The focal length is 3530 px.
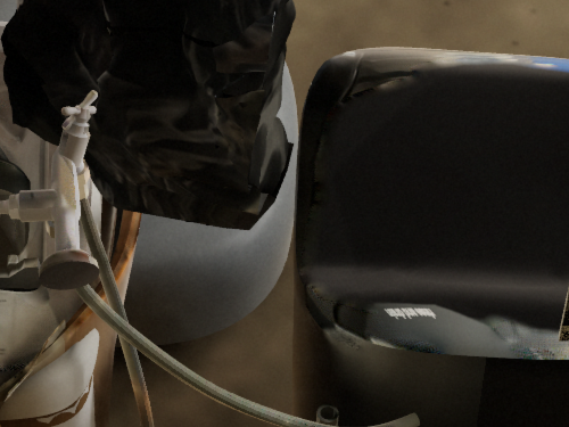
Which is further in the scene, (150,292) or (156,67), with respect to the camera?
(150,292)

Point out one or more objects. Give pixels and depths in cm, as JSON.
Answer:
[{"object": "white double tap", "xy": [64, 261], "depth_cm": 365.3}, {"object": "thin grey hose", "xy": [147, 425], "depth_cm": 409.0}]

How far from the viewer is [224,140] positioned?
3949 millimetres

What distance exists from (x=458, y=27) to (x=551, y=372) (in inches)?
60.49

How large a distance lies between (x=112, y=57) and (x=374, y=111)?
52.4 centimetres

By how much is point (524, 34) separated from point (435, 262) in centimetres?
140.4

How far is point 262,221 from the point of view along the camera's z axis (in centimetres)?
503.6

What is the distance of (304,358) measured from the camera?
4232mm

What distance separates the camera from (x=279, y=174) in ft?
13.524

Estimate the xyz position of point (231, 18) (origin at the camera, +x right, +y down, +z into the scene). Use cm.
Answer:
(-5.8, -21.4, 388.6)

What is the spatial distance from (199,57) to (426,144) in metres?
0.484

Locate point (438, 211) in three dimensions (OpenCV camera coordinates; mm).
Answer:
(186, -3, 4245)

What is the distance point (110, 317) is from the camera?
386.6 centimetres

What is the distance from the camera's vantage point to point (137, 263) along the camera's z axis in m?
4.976

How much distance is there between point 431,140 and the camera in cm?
432.3

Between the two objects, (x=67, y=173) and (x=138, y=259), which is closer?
(x=67, y=173)

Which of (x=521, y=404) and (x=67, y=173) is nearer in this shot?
(x=67, y=173)

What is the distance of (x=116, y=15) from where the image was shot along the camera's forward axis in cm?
391.5
